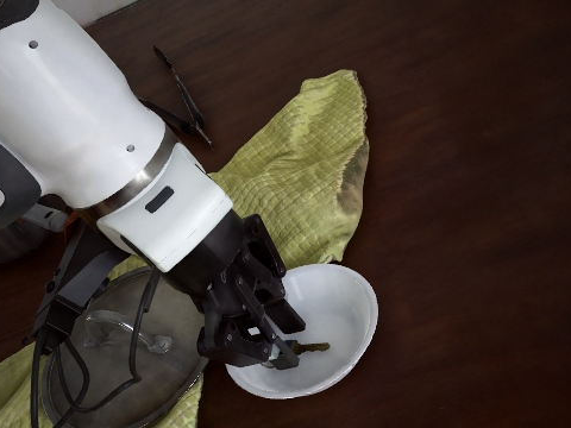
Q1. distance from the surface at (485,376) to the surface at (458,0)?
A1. My estimate is 56.2 centimetres.

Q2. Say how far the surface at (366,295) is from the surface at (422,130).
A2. Close to 25.2 centimetres.

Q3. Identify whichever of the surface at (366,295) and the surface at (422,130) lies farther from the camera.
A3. The surface at (422,130) is more distant.

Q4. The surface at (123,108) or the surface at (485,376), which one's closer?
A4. The closer one is the surface at (123,108).

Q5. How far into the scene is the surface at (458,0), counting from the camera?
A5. It's 99.2 centimetres away.

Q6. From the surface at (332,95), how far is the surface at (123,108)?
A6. Best guess: 45.4 centimetres.

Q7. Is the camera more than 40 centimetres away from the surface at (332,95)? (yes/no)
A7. yes

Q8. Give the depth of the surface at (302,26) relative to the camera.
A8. Somewhere near 110.6 centimetres.

